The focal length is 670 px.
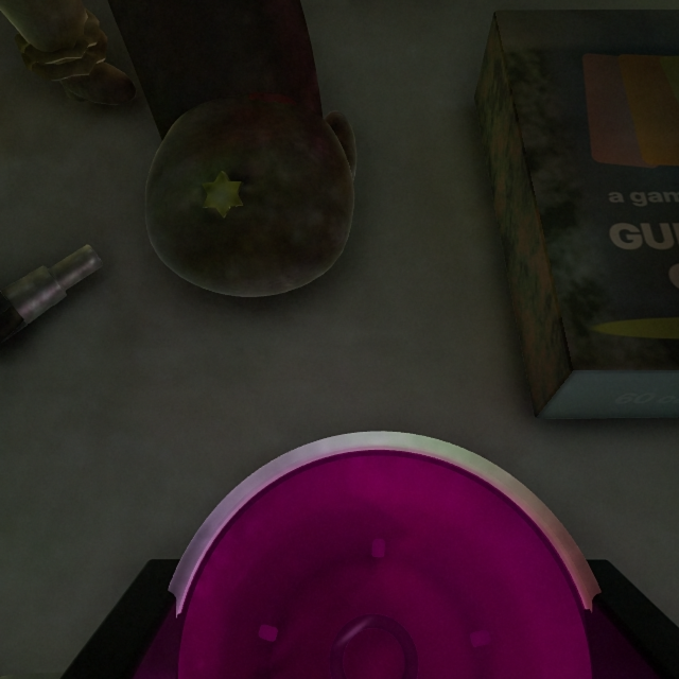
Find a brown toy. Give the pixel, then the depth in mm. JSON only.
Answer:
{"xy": [227, 157], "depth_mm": 127}

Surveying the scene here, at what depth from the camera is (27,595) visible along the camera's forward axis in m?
0.133

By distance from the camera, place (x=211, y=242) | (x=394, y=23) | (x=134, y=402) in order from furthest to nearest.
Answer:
(x=394, y=23) → (x=134, y=402) → (x=211, y=242)

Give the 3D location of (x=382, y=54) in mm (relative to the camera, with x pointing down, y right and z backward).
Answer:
(-85, 13, -199)

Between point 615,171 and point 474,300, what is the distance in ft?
0.138

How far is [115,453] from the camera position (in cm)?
14.6

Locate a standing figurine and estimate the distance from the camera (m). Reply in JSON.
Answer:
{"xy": [48, 27], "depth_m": 0.165}

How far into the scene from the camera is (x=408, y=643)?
0.365 ft

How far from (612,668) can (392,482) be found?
4.0 cm

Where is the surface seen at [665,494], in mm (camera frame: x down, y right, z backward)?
(33, 69, -140)

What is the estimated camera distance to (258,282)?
5.41 inches

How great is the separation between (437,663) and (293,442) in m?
0.054

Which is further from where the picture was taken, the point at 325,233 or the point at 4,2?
the point at 4,2

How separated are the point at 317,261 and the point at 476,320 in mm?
44

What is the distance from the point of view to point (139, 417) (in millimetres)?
149

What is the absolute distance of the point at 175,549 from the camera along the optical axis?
13.6 cm

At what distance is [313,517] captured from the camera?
0.112 m

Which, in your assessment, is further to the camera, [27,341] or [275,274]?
[27,341]

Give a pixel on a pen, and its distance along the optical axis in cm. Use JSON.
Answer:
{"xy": [14, 310], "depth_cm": 15.1}

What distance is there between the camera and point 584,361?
0.123m
